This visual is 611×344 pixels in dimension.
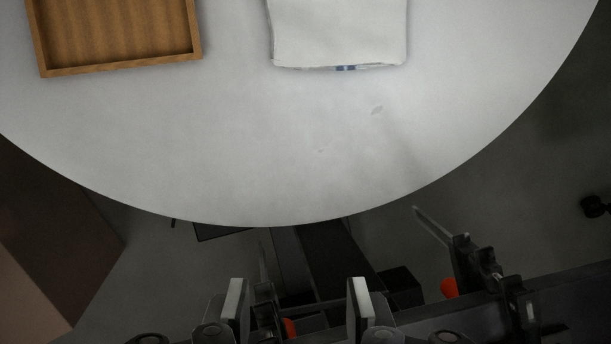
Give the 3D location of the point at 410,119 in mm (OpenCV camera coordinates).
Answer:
(134, -67, 709)

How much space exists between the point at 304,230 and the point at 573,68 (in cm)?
94.2

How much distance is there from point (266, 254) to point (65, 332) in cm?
59.5

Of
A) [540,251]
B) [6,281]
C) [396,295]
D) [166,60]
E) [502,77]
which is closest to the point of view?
[166,60]

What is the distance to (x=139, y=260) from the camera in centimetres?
146.3

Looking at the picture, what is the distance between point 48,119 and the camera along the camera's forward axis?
25.85 inches

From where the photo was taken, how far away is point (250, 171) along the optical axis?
697 mm

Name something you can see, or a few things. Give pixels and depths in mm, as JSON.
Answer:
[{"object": "wooden tray", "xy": [42, 61], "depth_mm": 620}, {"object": "clamp", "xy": [475, 263], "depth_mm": 512}]

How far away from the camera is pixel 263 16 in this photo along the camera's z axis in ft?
2.175

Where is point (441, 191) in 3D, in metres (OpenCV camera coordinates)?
(0.374, 0.053, 1.526)

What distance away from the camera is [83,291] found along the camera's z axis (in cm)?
112.5

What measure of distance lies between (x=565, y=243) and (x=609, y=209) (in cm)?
16.0

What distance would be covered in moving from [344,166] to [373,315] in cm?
53.6

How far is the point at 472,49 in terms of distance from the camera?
0.701 meters

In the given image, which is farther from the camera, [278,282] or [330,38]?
[278,282]

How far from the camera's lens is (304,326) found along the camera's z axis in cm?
130.8

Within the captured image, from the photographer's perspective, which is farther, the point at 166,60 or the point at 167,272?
the point at 167,272

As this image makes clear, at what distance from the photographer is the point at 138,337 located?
0.531 ft
